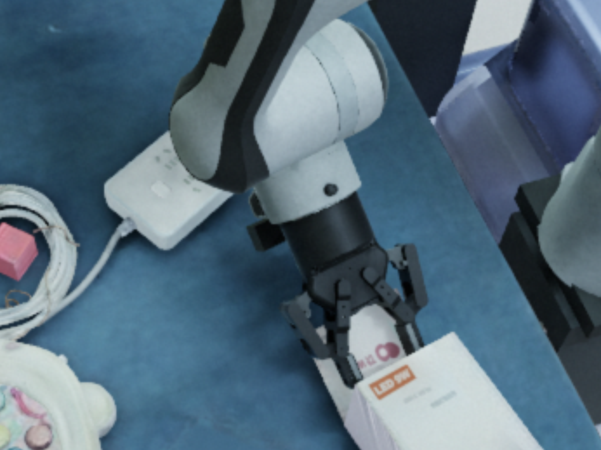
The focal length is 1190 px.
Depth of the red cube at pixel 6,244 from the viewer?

3.7 ft.

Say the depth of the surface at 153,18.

4.4 ft.

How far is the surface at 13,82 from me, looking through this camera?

4.2 ft.

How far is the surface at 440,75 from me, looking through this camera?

5.4 ft.

